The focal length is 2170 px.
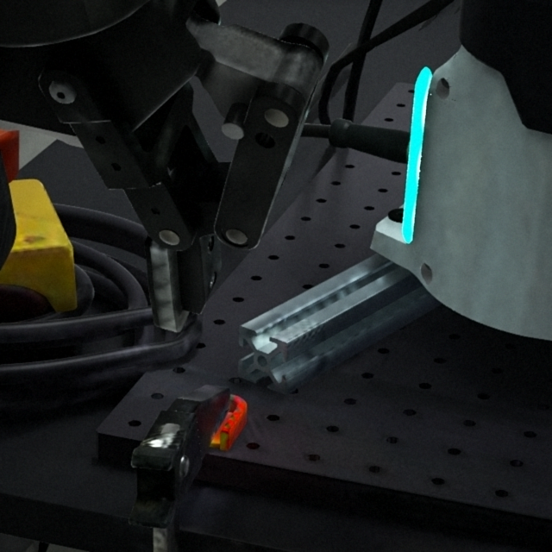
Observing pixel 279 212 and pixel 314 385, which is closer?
pixel 314 385

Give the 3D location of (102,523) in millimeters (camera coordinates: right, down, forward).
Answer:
(-67, 96, 838)

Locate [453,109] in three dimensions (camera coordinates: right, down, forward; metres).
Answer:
(0.074, -0.069, 0.902)

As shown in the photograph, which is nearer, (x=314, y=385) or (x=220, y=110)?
(x=220, y=110)

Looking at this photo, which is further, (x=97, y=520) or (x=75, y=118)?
(x=97, y=520)

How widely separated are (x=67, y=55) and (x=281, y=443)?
1.297 ft

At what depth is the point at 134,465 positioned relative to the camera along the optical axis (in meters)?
0.788

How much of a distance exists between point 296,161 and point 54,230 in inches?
10.57

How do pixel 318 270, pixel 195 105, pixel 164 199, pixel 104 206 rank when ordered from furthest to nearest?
pixel 195 105 > pixel 104 206 > pixel 318 270 > pixel 164 199

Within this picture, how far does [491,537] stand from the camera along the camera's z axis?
0.830m

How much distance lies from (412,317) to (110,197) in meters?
0.220

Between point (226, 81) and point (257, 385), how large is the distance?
42.9 centimetres

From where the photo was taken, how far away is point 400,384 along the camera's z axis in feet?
3.006

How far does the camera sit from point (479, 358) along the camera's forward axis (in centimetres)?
94.1

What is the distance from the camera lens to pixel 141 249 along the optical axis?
1.012m

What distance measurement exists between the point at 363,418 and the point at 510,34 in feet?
0.549

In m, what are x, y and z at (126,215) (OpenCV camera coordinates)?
(-0.076, -0.031, 1.104)

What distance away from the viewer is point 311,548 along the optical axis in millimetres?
819

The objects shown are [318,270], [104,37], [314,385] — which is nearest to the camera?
[104,37]

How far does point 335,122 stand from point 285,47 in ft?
1.616

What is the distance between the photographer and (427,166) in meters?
0.922

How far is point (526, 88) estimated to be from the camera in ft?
2.815

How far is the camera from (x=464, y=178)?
89.9 cm
